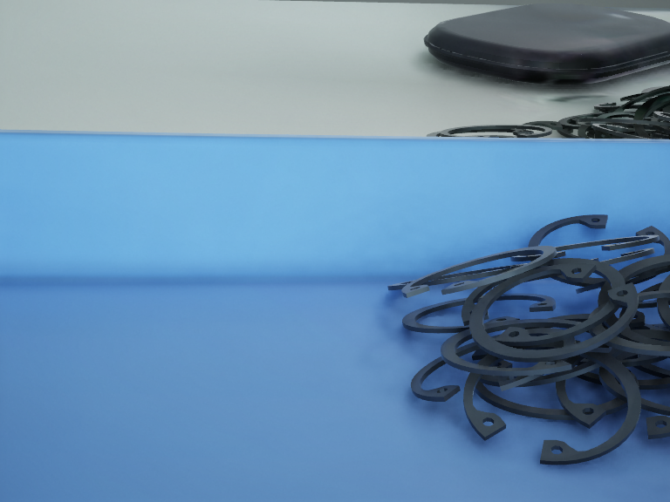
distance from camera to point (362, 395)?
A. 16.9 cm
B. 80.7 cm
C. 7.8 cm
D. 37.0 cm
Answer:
D.
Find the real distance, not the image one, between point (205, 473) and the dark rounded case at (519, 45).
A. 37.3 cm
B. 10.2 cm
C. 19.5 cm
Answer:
A.
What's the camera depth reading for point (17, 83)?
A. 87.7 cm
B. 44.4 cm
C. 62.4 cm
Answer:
C.
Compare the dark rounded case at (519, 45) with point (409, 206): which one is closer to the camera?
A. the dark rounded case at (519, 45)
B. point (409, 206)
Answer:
B.
